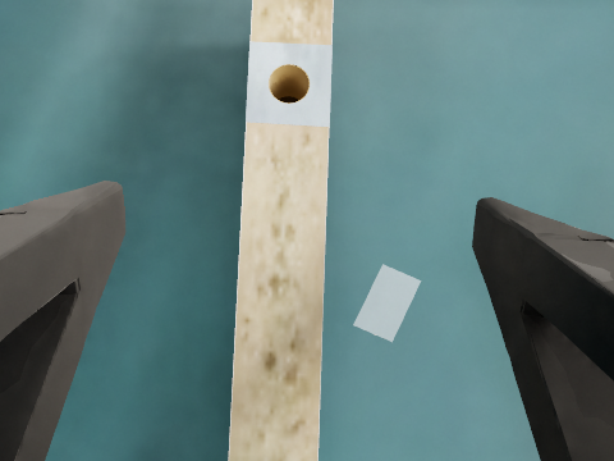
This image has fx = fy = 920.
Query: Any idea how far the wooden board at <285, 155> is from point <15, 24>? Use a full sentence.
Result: Going straight from the wooden board at <285, 155> to point <15, 24> covers 10.2 cm.
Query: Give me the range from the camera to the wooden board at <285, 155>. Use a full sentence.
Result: From the viewpoint of this photo, the wooden board at <285, 155> is 17.7 cm away.
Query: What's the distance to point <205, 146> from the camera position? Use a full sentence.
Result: The camera is separated from point <205, 146> by 23.3 cm.
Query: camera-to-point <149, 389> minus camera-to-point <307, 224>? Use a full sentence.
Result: In this image, point <149, 389> is behind point <307, 224> by roughly 4.6 cm.
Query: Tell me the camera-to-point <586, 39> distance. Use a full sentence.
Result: Looking through the camera, point <586, 39> is about 24.2 cm away.
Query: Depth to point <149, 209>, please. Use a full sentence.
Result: Point <149, 209> sits 23.0 cm from the camera.
